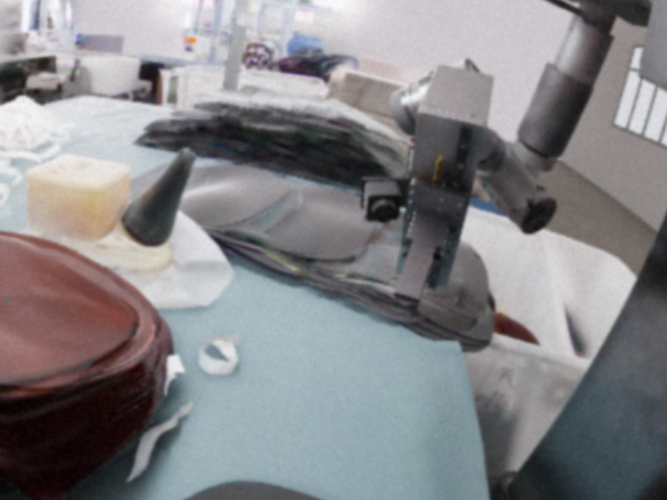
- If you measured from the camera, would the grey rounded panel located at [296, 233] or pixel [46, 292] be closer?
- Pixel [46, 292].
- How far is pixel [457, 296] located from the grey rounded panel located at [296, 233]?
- 25.6 centimetres.
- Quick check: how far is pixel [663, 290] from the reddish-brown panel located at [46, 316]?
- 46.1 centimetres.
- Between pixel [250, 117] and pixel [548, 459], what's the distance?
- 93.0 centimetres.
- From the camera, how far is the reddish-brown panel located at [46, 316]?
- 29.6 centimetres.
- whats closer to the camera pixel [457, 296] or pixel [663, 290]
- Pixel [663, 290].
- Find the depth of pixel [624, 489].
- 28.9 centimetres.
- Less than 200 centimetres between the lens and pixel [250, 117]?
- Yes.
